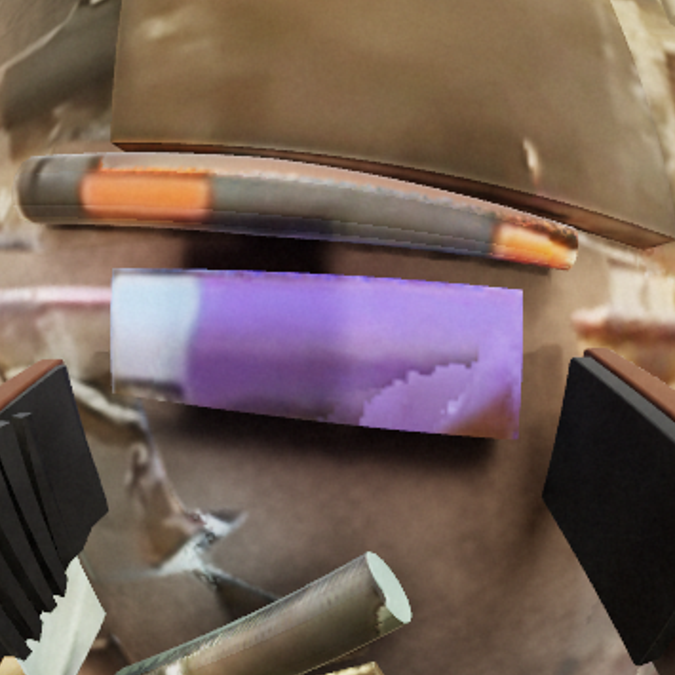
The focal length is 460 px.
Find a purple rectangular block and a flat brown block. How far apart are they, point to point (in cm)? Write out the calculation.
Purple rectangular block: pixel (200, 339), depth ≈ 7.1 cm
Flat brown block: pixel (369, 57), depth ≈ 6.3 cm
Offset in the image plane ≈ 5.2 cm
Depth offset = 7.1 - 6.3 = 0.8 cm
Straight-line distance = √(offset in the image plane² + depth offset²) = √(5.2² + 0.8²) = 5.3 cm
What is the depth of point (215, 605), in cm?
8.5
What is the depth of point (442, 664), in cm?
8.0
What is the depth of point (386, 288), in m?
0.067
